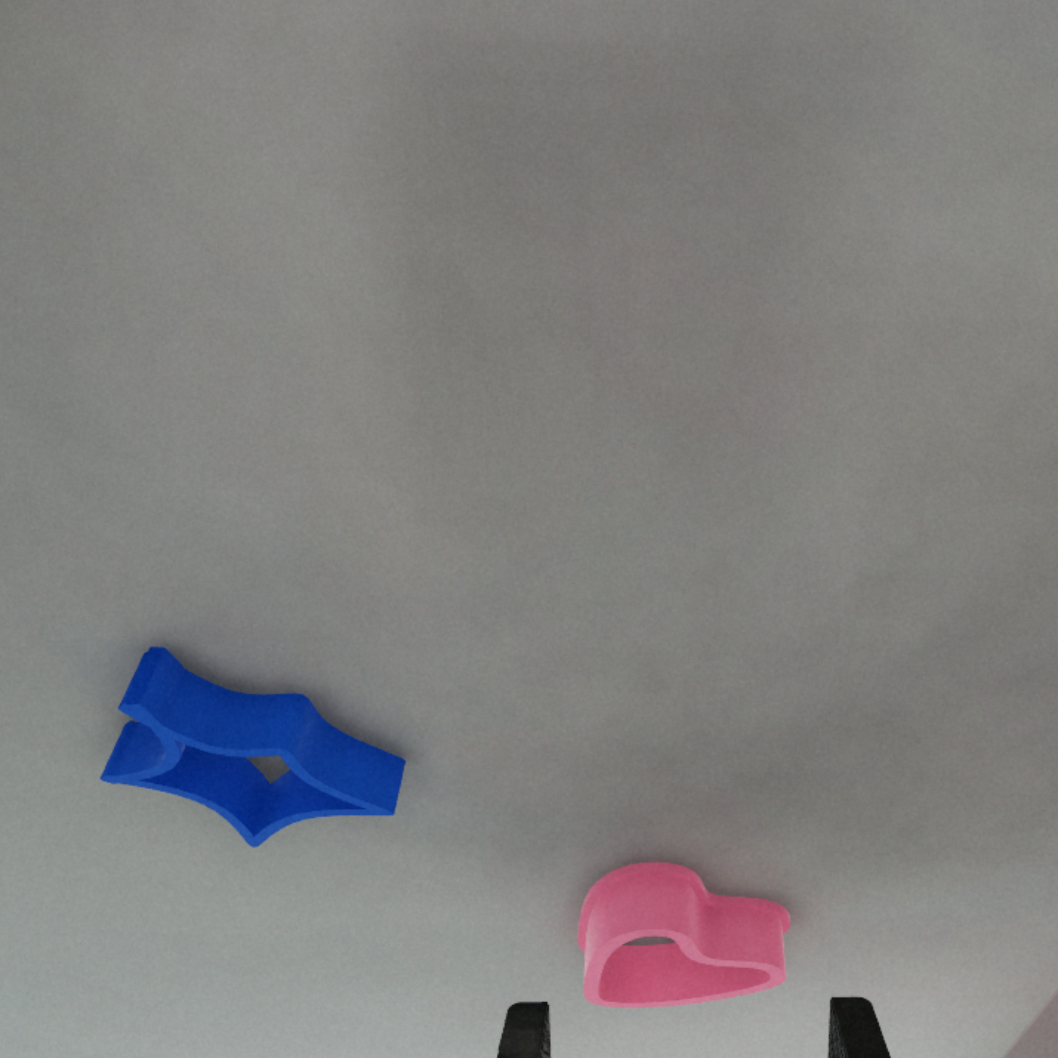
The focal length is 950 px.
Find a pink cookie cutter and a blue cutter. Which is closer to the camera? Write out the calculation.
Pink cookie cutter: at (676, 909), depth ≈ 20.1 cm
Blue cutter: at (175, 727), depth ≈ 14.9 cm
Depths: 14.9 < 20.1
Closer: blue cutter
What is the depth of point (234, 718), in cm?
15.6
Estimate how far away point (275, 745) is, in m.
0.152
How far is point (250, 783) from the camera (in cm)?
17.4
